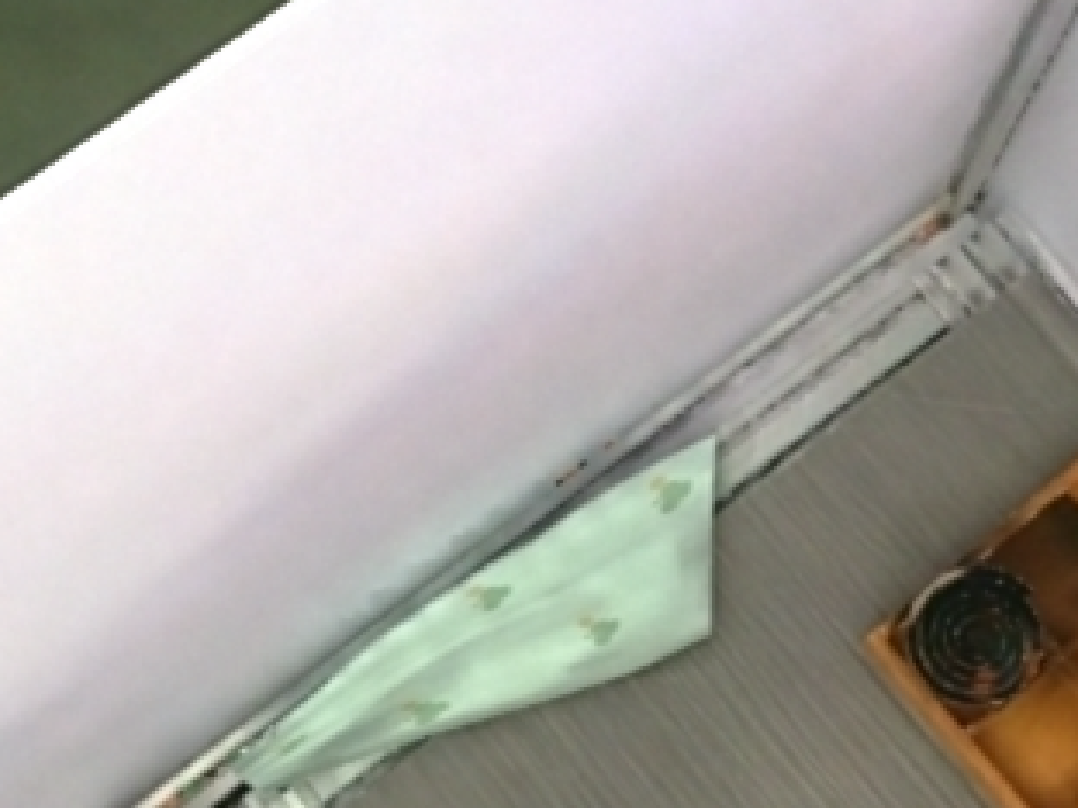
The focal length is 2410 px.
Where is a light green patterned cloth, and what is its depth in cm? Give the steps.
Location: (509, 643)
Endpoints: (252, 783), (711, 533)
Size in pixels = √((711 − 252)² + (783 − 533)²) = 523 px
Physical size ≈ 33.8 cm
Distance from the camera = focal length × physical size / size in pixels = 2410 × 33.8 / 523 = 155.8 cm
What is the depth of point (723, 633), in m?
1.600
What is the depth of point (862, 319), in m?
1.672
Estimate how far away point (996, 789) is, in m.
1.530
